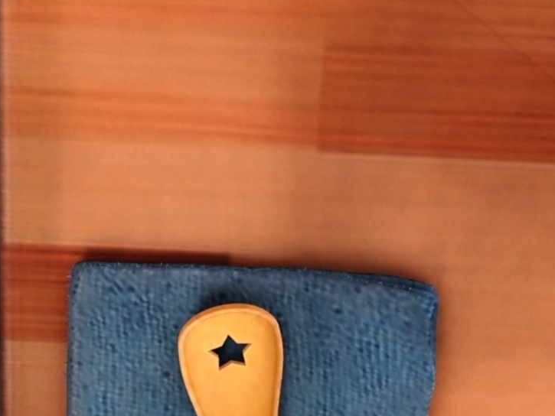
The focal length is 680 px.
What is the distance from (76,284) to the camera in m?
0.19

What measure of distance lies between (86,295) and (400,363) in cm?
8.8

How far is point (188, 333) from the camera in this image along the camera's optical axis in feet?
0.59

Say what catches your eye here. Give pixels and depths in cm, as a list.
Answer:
- yellow brush (246,404): 19.1 cm

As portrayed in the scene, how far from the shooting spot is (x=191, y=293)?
0.620 ft

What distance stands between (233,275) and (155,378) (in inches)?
1.47

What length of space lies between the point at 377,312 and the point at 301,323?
21 millimetres

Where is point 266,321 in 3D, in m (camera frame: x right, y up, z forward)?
(-0.003, -0.030, 0.182)

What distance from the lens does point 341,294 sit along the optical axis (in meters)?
0.19

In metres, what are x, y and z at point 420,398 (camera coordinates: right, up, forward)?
(0.040, -0.053, 0.194)

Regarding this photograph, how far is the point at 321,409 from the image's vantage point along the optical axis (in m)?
0.20

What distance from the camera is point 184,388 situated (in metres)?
0.20

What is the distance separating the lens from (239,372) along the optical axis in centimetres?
18.9

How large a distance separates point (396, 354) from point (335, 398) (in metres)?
0.02

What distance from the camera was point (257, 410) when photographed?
19.2 cm
